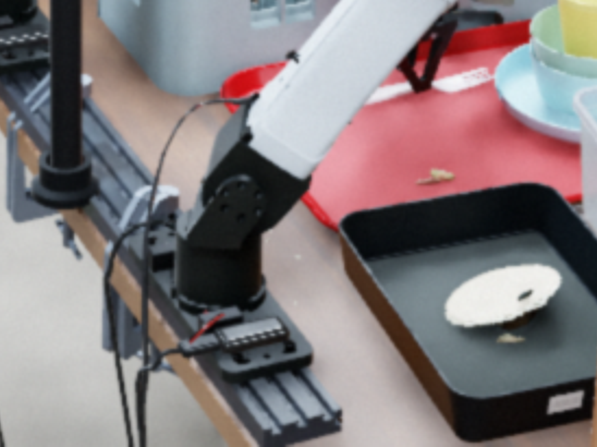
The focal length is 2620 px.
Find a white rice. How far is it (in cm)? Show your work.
Pixel: (497, 295)
Opposite edges: (446, 309), (559, 280)
Size in pixels = √((559 − 446)² + (309 − 280)²) = 117 px
Actual size ≈ 8.9 cm
Distance = focal length × actual size ÷ size in pixels = 2620 × 8.9 ÷ 117 = 199.3 cm
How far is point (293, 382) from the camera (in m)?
1.861
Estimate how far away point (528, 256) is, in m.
2.063
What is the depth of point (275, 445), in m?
1.820
